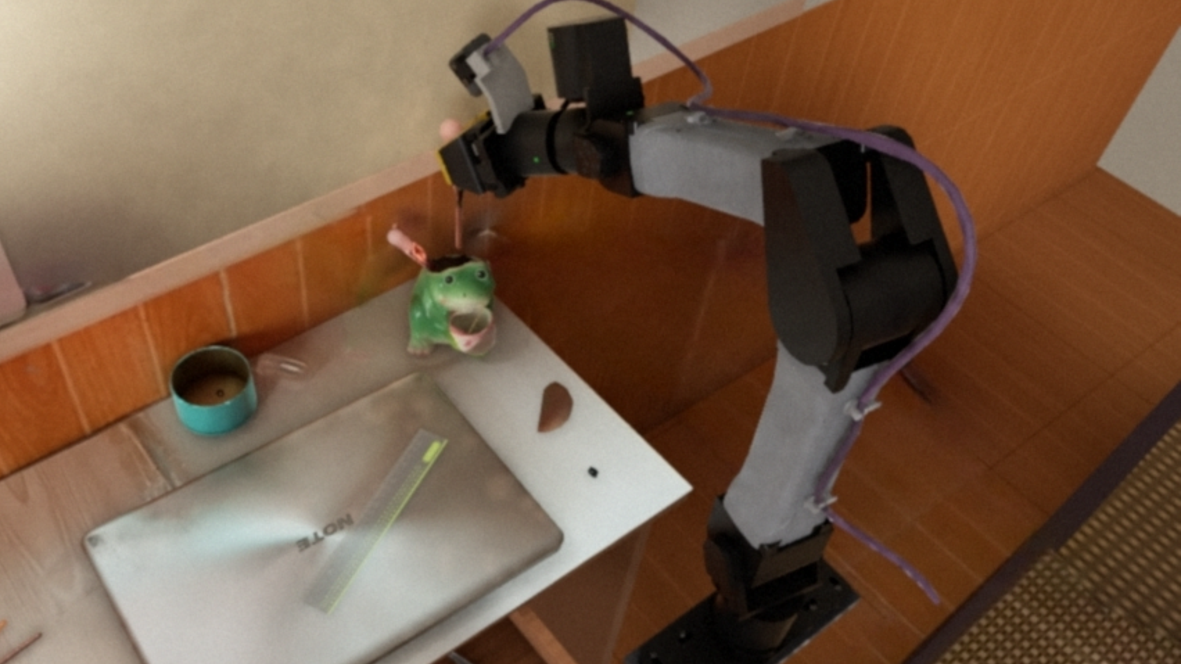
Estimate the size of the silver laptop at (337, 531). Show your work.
Physical span ≈ 36.1 cm
Edges: (137, 655), (486, 441)
Apparent span = √((486 - 137)² + (655 - 441)²) = 409 px
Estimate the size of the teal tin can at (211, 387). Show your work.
Physical span ≈ 9.1 cm
Edges: (204, 348), (221, 435)
Apparent span = √((221 - 204)² + (435 - 348)²) = 89 px
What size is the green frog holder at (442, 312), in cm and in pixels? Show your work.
Physical span ≈ 9.8 cm
Edges: (451, 344), (454, 255)
Apparent span = √((454 - 451)² + (344 - 255)²) = 89 px
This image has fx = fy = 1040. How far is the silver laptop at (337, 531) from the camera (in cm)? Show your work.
Depth = focal length × physical span / apparent span = 1040 × 36.1 / 409 = 91.8 cm
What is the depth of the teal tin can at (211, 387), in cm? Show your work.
Depth = focal length × physical span / apparent span = 1040 × 9.1 / 89 = 106.3 cm
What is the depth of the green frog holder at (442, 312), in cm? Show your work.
Depth = focal length × physical span / apparent span = 1040 × 9.8 / 89 = 114.5 cm
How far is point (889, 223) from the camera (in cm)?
64.2
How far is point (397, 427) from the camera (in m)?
1.010
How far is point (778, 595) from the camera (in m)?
0.827
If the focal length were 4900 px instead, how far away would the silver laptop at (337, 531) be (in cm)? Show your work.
Depth = focal length × physical span / apparent span = 4900 × 36.1 / 409 = 432.5 cm
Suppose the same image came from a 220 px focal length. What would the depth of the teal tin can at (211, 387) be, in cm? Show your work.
Depth = focal length × physical span / apparent span = 220 × 9.1 / 89 = 22.5 cm
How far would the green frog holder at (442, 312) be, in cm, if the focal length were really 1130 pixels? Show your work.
Depth = focal length × physical span / apparent span = 1130 × 9.8 / 89 = 124.4 cm
